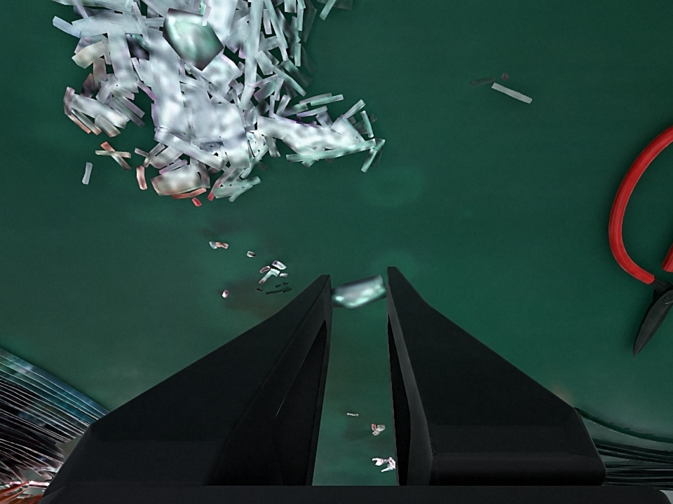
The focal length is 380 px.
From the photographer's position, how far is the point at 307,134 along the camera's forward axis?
5.13 inches

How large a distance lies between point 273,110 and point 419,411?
10.8 centimetres

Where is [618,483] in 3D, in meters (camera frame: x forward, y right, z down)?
(0.297, 0.242, 0.199)

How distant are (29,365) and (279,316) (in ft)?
0.799

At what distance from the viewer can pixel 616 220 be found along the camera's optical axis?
0.461 ft

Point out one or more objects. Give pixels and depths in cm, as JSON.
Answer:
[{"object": "silver scrap", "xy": [371, 286], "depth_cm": 11.6}]

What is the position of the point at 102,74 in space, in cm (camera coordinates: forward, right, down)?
(12.7, -7.2, -5.5)

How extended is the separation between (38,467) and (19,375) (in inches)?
4.18

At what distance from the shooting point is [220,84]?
0.401ft

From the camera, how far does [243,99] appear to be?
0.122m

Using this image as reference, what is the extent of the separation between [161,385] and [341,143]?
97mm

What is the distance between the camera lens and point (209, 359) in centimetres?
6.7

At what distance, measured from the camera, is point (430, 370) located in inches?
2.12

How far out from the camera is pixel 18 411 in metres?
0.269

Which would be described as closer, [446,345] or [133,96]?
[446,345]

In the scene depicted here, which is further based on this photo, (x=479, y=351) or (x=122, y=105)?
(x=122, y=105)

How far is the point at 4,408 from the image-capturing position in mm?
263

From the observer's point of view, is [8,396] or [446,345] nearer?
[446,345]
